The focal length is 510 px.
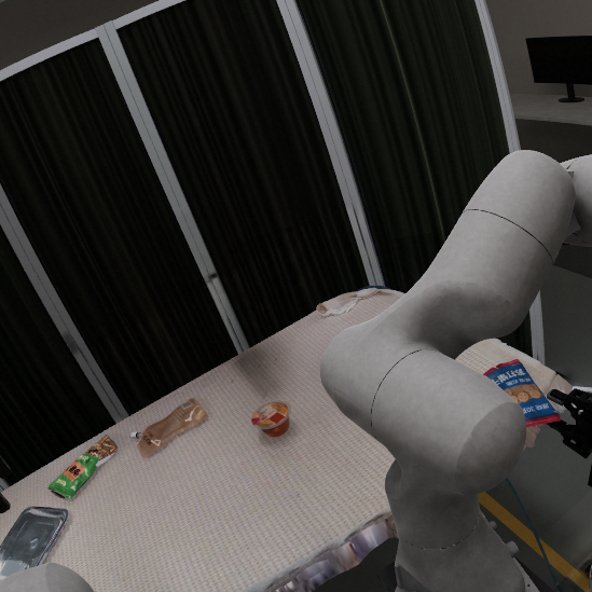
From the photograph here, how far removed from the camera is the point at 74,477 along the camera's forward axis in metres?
1.081

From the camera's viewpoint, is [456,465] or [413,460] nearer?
[456,465]

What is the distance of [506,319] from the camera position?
18.03 inches

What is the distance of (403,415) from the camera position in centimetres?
43.1

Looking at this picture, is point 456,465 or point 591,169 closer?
point 456,465

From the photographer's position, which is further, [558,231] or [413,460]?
[558,231]

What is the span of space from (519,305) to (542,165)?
148mm

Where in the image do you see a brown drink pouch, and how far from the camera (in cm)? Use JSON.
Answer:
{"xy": [190, 408], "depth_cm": 118.8}

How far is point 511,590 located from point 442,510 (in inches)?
6.96

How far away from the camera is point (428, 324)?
0.490 metres

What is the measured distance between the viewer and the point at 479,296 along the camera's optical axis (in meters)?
0.451

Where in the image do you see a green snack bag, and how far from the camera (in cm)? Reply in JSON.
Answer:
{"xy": [104, 445], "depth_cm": 117.5}

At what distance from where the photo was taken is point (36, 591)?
1.140 feet

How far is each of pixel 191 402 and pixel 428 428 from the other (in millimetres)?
917

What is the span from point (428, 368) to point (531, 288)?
132mm

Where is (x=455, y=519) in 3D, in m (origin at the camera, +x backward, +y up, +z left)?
(-0.505, -0.242, -0.179)

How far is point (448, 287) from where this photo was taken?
0.466 metres

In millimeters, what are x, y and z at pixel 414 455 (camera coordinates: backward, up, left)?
(-420, -137, -105)

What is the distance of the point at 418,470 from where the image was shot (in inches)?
16.85
